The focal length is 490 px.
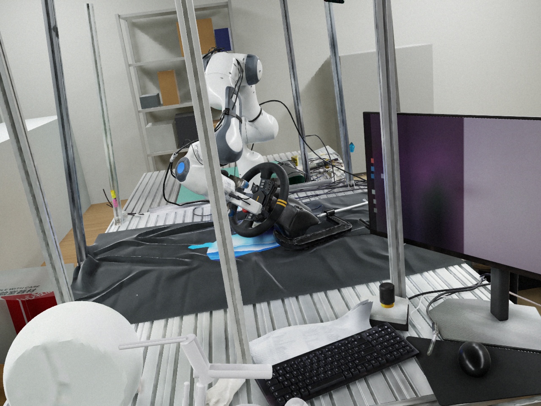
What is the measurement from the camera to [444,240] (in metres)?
1.136

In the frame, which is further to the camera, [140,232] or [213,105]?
[140,232]

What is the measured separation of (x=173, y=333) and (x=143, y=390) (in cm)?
21.4

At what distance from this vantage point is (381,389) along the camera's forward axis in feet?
3.171

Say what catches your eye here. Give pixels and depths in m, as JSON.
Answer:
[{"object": "black keyboard", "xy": [301, 374], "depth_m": 1.011}, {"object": "black computer mouse", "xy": [479, 357], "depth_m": 0.967}]

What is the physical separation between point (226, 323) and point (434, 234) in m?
0.570

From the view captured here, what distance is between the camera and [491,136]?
0.977 metres

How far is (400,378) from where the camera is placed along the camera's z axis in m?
0.990

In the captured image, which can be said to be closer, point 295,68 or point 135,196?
point 295,68

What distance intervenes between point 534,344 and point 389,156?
0.498 m

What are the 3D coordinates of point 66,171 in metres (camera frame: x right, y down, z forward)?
(-0.667, -0.102, 1.609)

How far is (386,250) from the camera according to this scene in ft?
5.133

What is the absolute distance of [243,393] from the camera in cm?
100.6

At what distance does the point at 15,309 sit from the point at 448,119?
219.8 centimetres

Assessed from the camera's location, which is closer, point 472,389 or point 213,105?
point 472,389

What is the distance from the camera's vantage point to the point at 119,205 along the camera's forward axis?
84.78 inches

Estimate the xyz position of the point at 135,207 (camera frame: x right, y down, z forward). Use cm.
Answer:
(-67.2, 2.0, 244.1)

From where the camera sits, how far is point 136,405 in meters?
1.011
